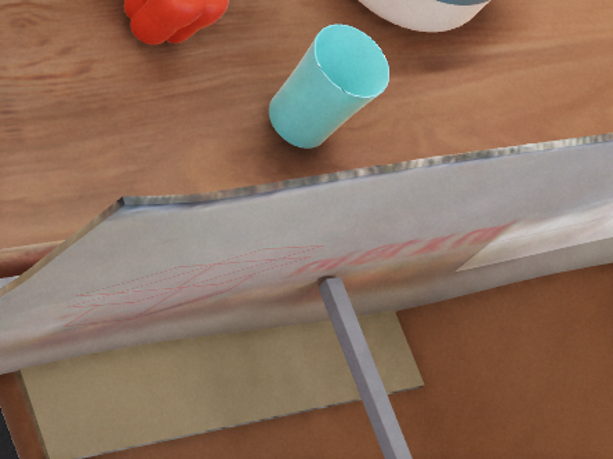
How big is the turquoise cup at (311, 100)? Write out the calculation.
Real size: about 7.7 cm
Endpoints: (278, 133), (372, 40)
Size in the image = sqrt((372 - 278)^2 + (133 - 40)^2) = 132 px
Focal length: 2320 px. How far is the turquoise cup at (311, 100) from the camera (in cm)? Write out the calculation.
Depth = focal length * real size / size in the image = 2320 * 7.7 / 132 = 135.3 cm
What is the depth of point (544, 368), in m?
1.525
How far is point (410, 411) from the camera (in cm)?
144.5
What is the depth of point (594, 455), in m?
1.508
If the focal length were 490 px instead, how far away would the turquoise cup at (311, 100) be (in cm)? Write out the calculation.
Depth = focal length * real size / size in the image = 490 * 7.7 / 132 = 28.6 cm
